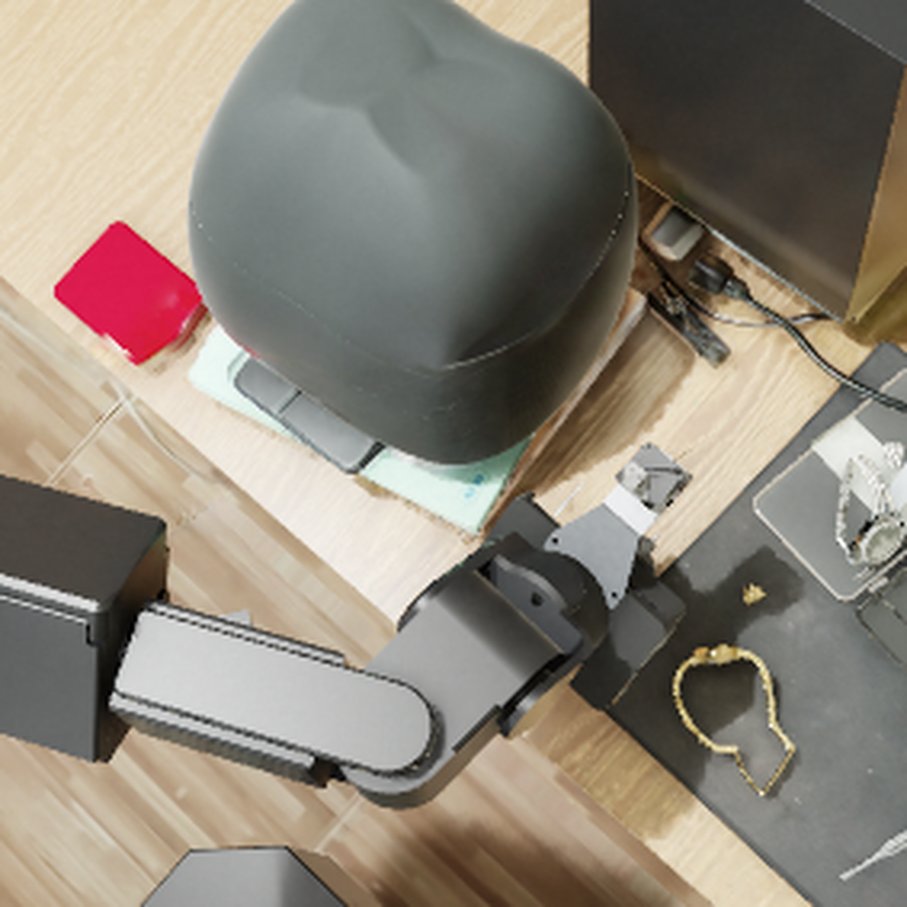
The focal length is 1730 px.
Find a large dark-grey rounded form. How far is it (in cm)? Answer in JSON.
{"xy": [363, 251], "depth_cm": 84.8}
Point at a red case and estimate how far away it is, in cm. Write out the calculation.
Pixel: (136, 293)
Edges: (83, 256), (185, 341)
Size in pixels = sqrt((185 - 83)^2 + (341 - 256)^2) = 133 px
True size: about 8.9 cm
Distance = focal length * true size / size in pixels = 1730 * 8.9 / 133 = 115.8 cm
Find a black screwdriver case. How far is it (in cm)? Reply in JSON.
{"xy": [905, 620], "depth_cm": 94.3}
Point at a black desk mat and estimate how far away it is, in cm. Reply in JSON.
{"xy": [889, 780], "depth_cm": 92.3}
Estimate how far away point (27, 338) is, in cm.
200.0
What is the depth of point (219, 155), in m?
0.887
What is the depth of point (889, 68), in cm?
73.8
